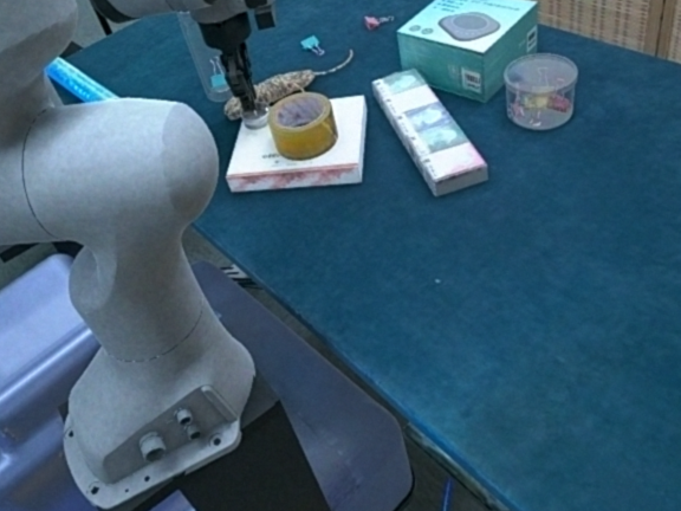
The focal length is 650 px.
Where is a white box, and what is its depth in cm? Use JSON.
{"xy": [251, 151], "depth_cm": 103.0}
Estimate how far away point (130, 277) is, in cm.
54.0
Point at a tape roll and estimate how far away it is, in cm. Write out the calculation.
Location: (305, 138)
Opposite edges: (272, 134), (334, 118)
Size in pixels = sqrt((334 - 272)^2 + (134 - 118)^2) = 64 px
Physical size: about 9.7 cm
Depth = focal length * physical size / size in pixels = 650 * 9.7 / 64 = 98.5 cm
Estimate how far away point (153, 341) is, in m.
0.604
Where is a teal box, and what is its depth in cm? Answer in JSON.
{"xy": [466, 60], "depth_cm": 101.7}
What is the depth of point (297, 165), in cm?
98.0
